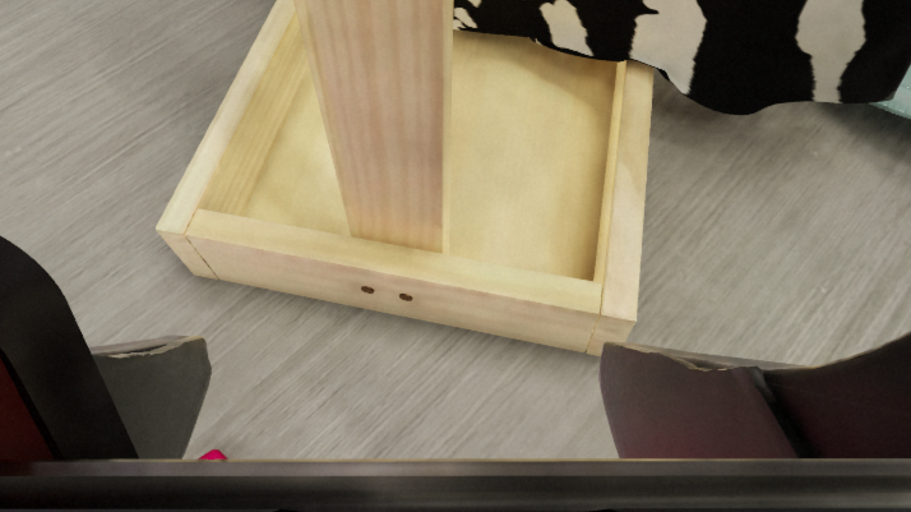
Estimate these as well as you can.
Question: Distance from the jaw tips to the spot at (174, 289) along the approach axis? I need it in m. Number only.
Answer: 0.177

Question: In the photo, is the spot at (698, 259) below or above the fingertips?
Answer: above

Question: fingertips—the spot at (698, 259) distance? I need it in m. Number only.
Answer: 0.272

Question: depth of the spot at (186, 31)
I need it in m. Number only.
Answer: 0.485

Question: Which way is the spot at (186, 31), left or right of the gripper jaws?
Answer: left

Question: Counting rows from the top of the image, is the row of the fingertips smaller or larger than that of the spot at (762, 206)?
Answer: larger

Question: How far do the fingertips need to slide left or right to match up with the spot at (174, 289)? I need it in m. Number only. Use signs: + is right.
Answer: -0.143

